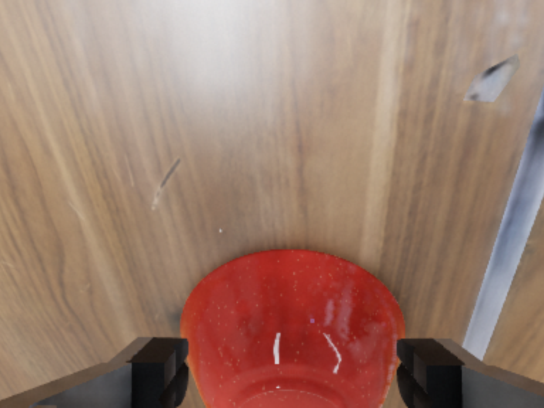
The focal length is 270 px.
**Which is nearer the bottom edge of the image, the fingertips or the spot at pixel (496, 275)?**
The fingertips.

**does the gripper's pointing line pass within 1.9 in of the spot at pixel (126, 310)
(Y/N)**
N.

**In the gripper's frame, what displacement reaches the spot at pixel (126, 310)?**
4.6 in left; 1.0 in down; 4.5 in forward.

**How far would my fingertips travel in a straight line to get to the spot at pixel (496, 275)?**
About 6.3 in.

